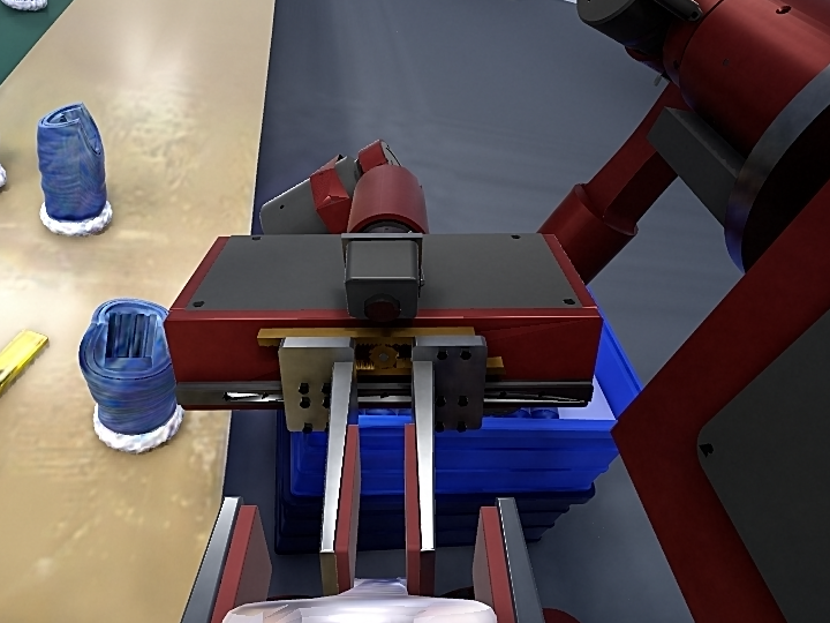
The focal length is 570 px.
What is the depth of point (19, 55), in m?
0.93
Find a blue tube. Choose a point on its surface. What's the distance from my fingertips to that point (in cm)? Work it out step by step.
Where the fingertips would meet: pixel (370, 538), depth ≈ 11.2 cm
Blue tube: pixel (59, 143), depth ≈ 58.1 cm
Forward = object depth − fingertip depth = 58.1 − 11.2 = 46.9 cm
Right of the fingertips ≈ -34.4 cm
Down from the fingertips ≈ -16.5 cm
Distance = √(forward² + right² + down²) = √(46.9² + (-34.4)² + (-16.5)²) = 60.5 cm
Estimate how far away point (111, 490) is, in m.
0.46
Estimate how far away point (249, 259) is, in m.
0.25
